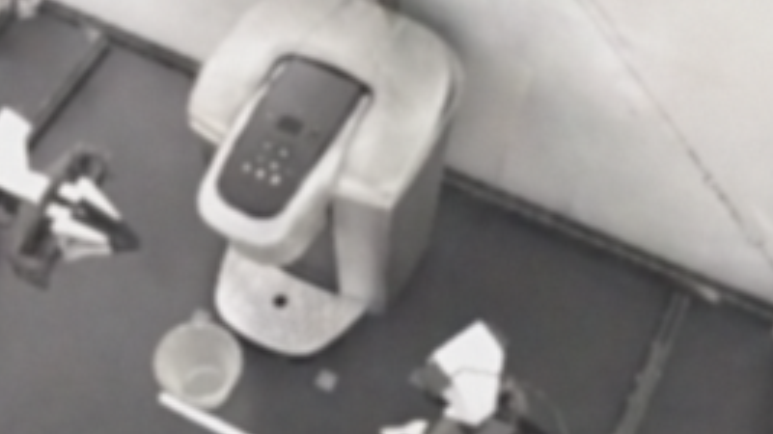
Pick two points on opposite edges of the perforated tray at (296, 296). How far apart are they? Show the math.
Real size ≈ 15.4 cm
Edges: (220, 282), (338, 334)
Apparent size = √((338 − 220)² + (334 − 282)²) = 129 px
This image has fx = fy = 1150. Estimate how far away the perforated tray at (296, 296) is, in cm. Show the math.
Distance = focal length × real size ÷ apparent size = 1150 × 15.4 ÷ 129 = 137.3 cm
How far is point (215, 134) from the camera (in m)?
1.166
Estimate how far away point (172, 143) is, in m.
1.499
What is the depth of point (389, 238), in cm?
118.4
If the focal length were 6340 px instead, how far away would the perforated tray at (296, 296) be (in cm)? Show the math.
Distance = focal length × real size ÷ apparent size = 6340 × 15.4 ÷ 129 = 756.9 cm
